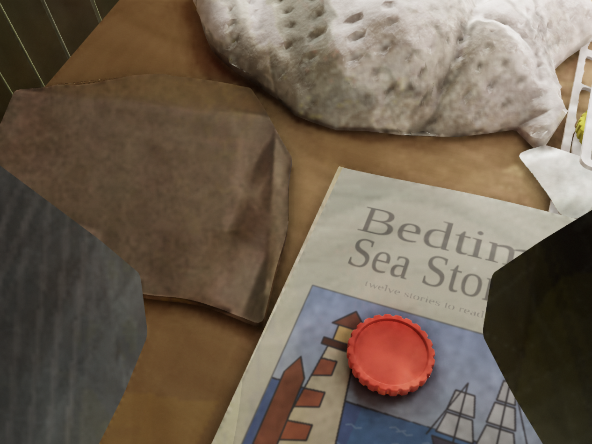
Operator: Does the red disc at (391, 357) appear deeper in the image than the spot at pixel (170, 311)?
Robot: No.
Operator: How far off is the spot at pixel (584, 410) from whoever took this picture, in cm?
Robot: 6.1
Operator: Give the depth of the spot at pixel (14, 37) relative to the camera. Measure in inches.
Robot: 37.5
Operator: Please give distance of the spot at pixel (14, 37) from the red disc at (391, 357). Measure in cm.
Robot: 96.8
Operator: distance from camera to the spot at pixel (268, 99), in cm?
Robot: 34.4
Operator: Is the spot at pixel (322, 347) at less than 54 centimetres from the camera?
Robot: Yes.
